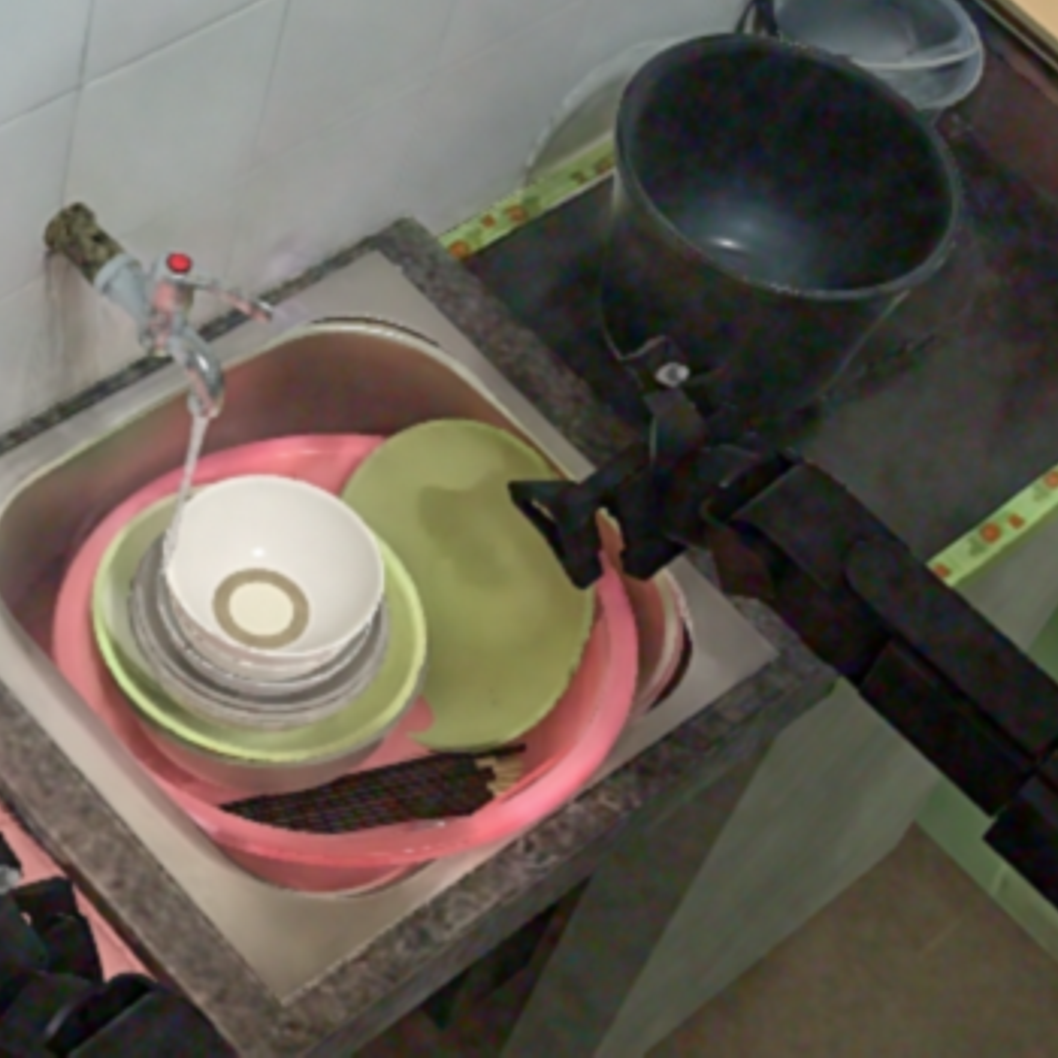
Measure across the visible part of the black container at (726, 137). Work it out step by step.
Real size ≈ 20.6 cm
Edge pixels: (614, 148), (908, 292)
Apparent size = √((908 - 614)² + (292 - 148)²) = 327 px
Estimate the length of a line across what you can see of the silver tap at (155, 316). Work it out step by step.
Real size ≈ 14.0 cm
Edge pixels: (63, 208), (223, 395)
Apparent size = √((223 - 63)² + (395 - 208)²) = 246 px
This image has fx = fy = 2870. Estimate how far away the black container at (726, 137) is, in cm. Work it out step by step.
Depth = focal length × real size / apparent size = 2870 × 20.6 / 327 = 180.8 cm
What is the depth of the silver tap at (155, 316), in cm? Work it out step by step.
Depth = focal length × real size / apparent size = 2870 × 14.0 / 246 = 163.3 cm
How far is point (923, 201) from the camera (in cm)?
189.5
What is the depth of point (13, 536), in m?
1.752
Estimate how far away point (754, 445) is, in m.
1.632
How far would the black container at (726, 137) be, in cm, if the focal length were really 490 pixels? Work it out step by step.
Depth = focal length × real size / apparent size = 490 × 20.6 / 327 = 30.9 cm
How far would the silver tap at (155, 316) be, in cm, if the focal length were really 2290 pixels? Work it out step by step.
Depth = focal length × real size / apparent size = 2290 × 14.0 / 246 = 130.3 cm
